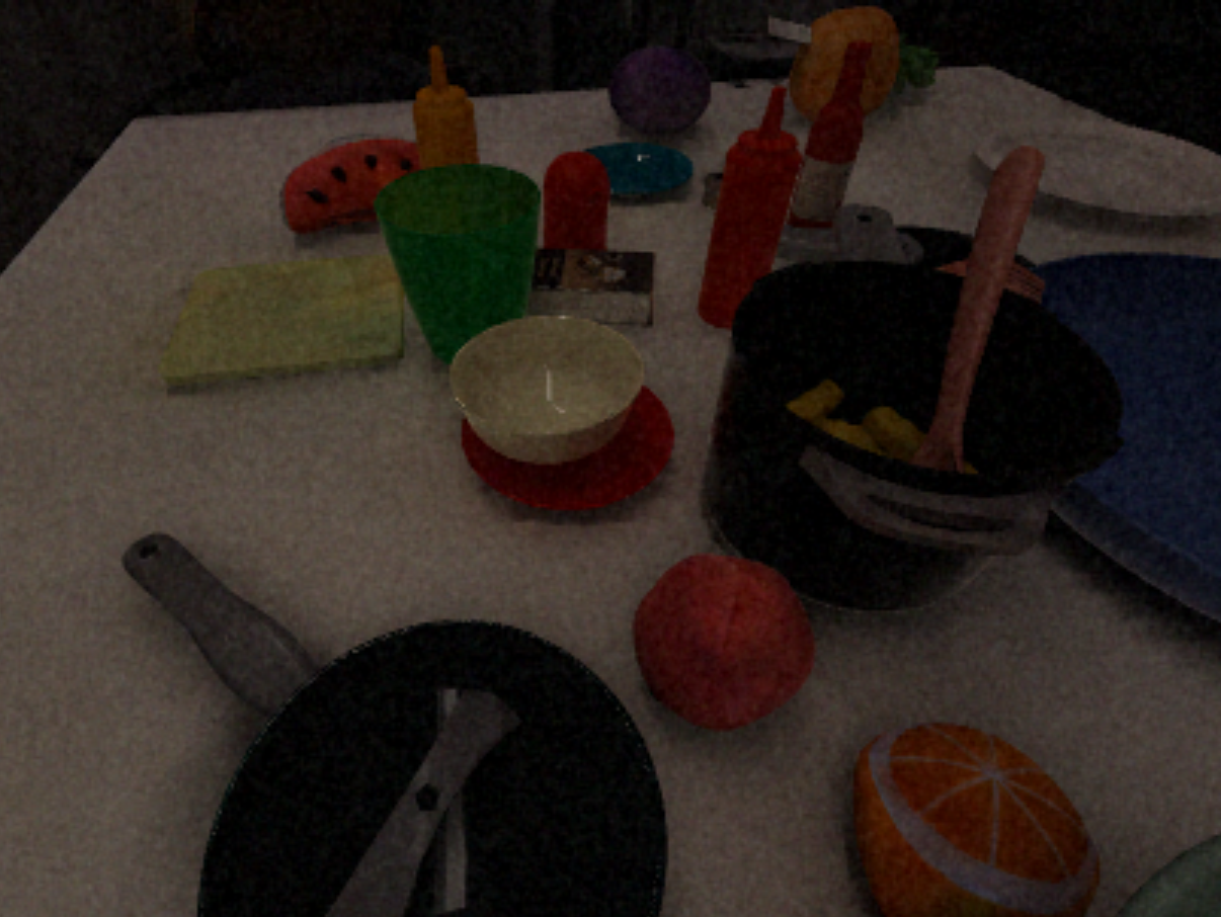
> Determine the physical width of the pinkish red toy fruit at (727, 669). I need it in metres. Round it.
Somewhere near 0.05 meters.
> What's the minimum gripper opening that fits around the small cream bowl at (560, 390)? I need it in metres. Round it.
My estimate is 0.08 meters.
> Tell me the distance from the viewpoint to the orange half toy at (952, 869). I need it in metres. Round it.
Close to 0.14 meters.
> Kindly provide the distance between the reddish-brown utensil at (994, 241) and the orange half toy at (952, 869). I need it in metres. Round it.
Roughly 0.20 meters.
